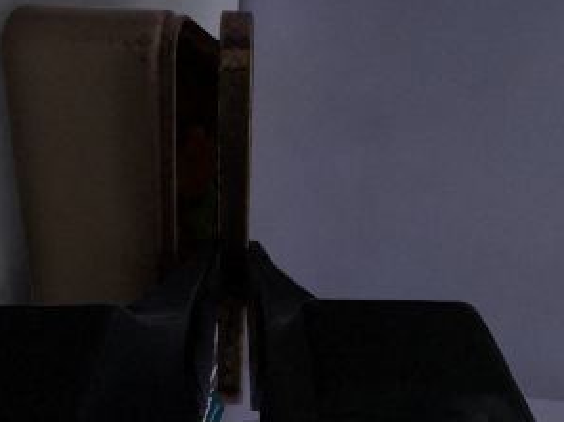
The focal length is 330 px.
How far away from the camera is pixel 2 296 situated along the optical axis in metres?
0.12

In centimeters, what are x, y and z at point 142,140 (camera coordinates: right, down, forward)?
(-5.1, -2.6, 11.2)

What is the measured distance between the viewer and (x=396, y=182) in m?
0.76

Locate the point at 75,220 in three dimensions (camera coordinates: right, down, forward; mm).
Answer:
(-81, 2, 123)

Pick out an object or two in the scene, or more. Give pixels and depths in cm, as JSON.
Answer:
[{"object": "beige box lid", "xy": [236, 132], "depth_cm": 11.6}]

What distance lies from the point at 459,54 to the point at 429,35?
0.07 m

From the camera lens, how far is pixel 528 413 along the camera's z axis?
36mm

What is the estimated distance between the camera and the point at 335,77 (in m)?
0.68

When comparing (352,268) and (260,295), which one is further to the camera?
(352,268)

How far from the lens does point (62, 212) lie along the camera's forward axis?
12.2 centimetres

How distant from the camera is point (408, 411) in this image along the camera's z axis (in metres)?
0.04

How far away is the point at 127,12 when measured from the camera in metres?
0.11

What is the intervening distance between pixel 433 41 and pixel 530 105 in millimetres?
245

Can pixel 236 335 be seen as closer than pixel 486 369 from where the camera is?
No

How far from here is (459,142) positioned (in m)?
0.73

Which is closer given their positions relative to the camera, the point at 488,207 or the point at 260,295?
the point at 260,295

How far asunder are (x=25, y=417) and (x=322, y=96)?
2.375ft

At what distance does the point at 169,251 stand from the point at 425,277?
80.9 centimetres
